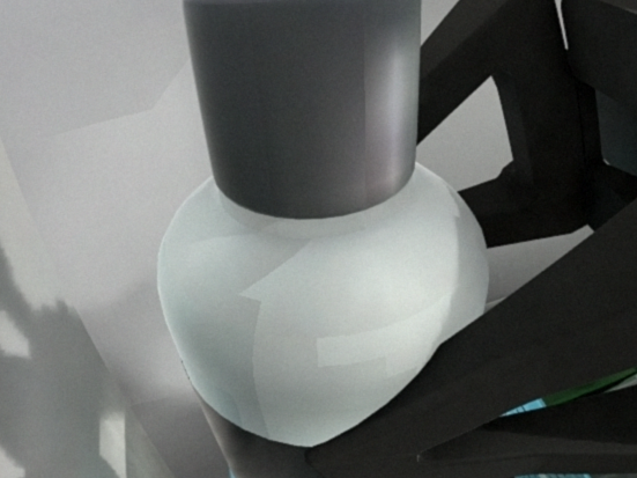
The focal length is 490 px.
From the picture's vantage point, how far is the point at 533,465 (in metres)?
0.065

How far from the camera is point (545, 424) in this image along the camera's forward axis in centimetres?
6.6

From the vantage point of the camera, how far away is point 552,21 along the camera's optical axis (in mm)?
83

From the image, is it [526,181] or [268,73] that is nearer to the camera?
[268,73]

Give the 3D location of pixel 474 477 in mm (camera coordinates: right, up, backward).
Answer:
(24, -36, -67)

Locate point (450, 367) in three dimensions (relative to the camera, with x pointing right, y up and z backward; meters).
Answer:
(0.015, -0.014, -0.053)

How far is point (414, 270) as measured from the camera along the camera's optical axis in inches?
2.19

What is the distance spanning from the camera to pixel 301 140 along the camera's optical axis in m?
0.048

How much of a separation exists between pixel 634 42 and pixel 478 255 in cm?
4.6

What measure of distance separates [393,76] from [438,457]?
0.051 metres

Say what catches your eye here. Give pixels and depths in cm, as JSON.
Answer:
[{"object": "bottle", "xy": [279, 373], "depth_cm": 5.3}]

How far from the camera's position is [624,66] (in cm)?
7.0

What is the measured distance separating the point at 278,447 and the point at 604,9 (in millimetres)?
87

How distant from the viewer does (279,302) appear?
0.054m

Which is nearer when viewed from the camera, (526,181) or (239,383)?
(239,383)

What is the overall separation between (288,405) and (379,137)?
1.27 inches

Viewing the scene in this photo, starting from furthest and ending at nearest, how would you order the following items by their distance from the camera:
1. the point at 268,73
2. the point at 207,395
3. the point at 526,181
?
1. the point at 526,181
2. the point at 207,395
3. the point at 268,73

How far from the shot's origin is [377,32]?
0.142 ft
